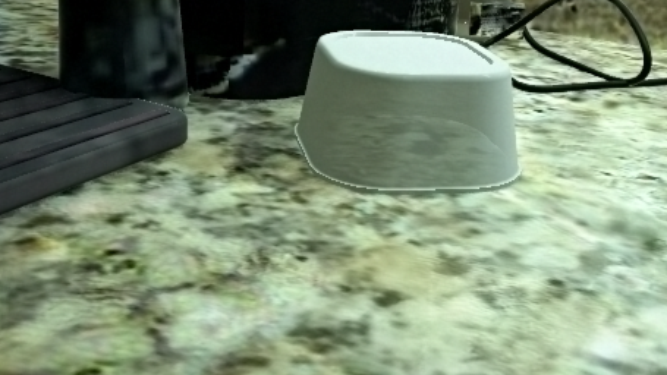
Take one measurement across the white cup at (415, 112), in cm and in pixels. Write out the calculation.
Physical size: about 8.2 cm
Endpoints: (300, 112), (514, 112)
Apparent size = 514 - 300 = 214 px
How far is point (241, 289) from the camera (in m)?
0.23
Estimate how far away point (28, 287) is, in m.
0.22
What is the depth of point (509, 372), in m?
0.20
